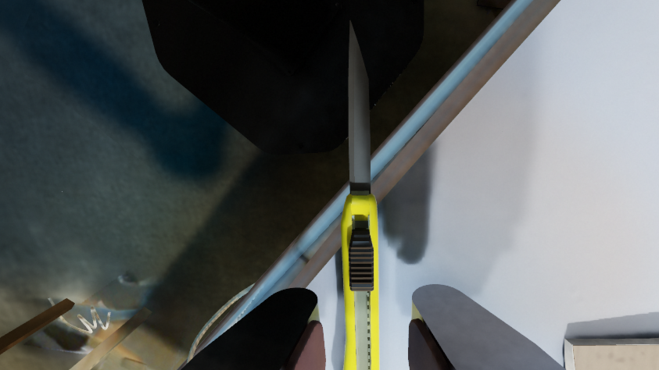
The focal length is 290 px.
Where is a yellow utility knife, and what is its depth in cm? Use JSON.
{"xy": [364, 362], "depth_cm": 14.6}
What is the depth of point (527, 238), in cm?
13.1
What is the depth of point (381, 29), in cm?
60.8
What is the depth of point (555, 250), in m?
0.133
